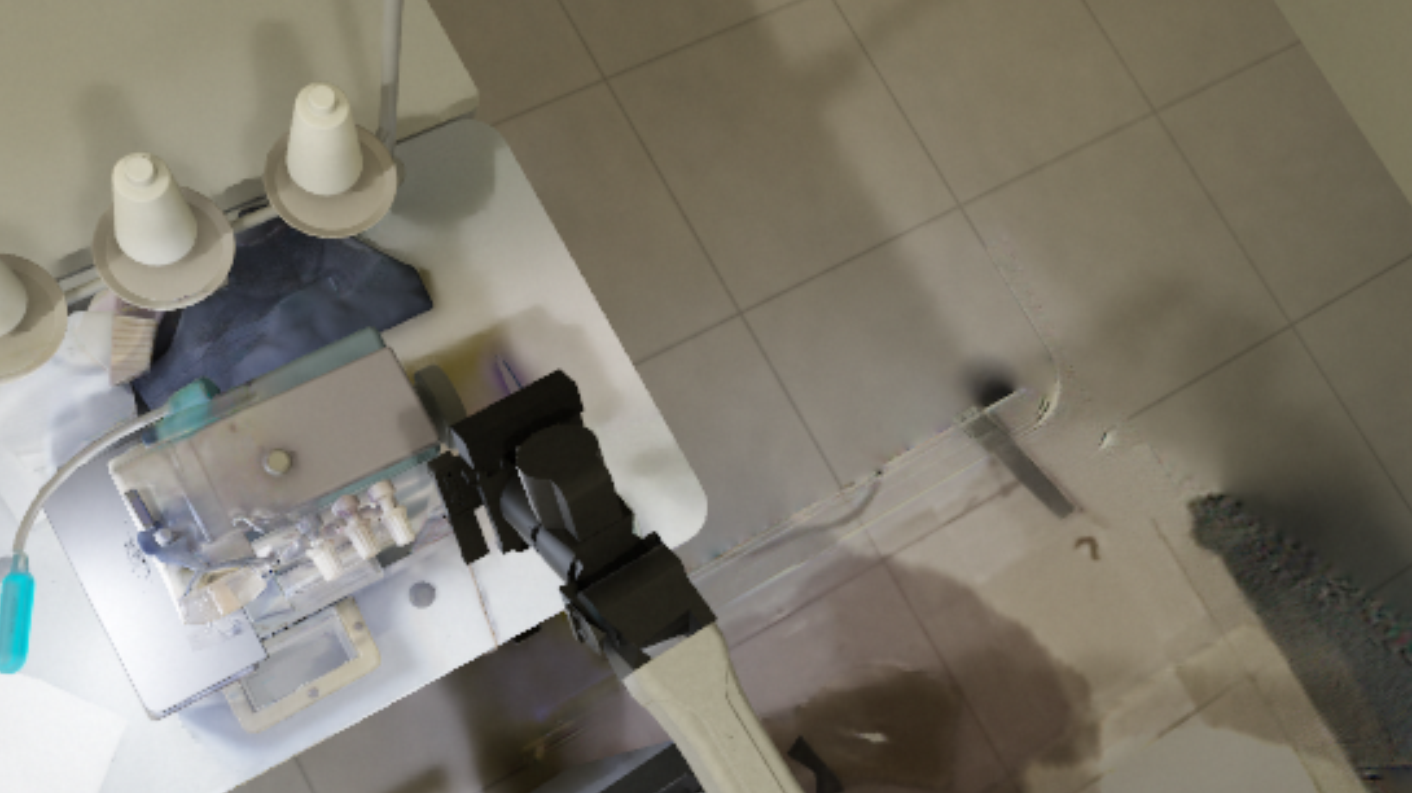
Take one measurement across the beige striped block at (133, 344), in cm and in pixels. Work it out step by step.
Actual size ≈ 5.9 cm
Edge pixels: (131, 380), (135, 316)
Size in the image = sqrt((135 - 131)^2 + (380 - 316)^2) = 64 px
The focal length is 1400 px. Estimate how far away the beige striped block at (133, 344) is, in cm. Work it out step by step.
Distance = focal length * actual size / size in the image = 1400 * 5.9 / 64 = 129.1 cm
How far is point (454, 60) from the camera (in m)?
1.475
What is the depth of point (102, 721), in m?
1.222
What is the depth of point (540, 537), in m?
0.991
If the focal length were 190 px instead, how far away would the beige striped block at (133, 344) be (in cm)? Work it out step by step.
Distance = focal length * actual size / size in the image = 190 * 5.9 / 64 = 17.5 cm
